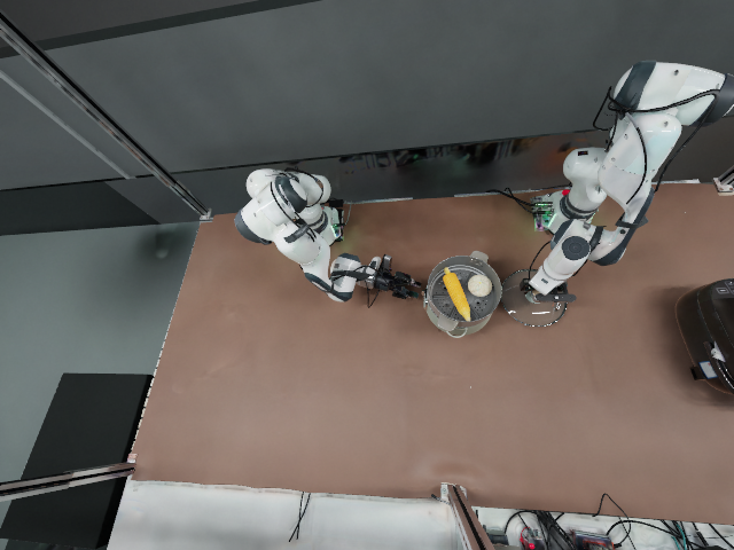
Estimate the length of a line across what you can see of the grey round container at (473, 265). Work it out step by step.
True span ~ 25.4 cm
Edges: (429, 302), (498, 279)
Span in pixels = sqrt((498 - 429)**2 + (302 - 279)**2) = 73 px
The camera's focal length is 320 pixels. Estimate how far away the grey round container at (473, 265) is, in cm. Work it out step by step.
Depth = focal length * true span / span in pixels = 320 * 25.4 / 73 = 111.3 cm
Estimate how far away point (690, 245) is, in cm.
123.1
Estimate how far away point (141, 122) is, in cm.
179.6
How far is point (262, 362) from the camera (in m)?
1.314
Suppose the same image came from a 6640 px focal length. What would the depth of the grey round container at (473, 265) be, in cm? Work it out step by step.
Depth = focal length * true span / span in pixels = 6640 * 25.4 / 73 = 2310.4 cm
